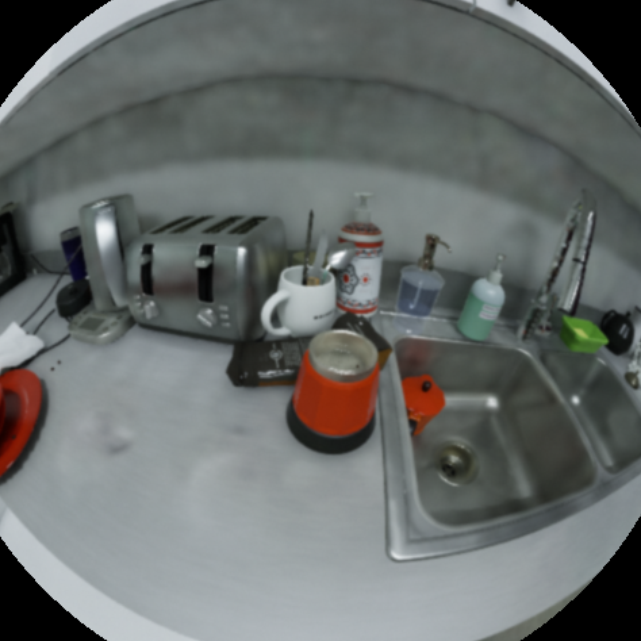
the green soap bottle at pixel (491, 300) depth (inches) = 17
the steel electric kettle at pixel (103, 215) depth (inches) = 12
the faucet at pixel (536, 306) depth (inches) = 18
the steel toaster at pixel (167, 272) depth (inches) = 14
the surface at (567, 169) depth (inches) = 15
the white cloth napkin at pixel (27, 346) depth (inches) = 11
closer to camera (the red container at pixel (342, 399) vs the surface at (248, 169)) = red container at pixel (342, 399)
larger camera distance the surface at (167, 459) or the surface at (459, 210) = surface at (459, 210)
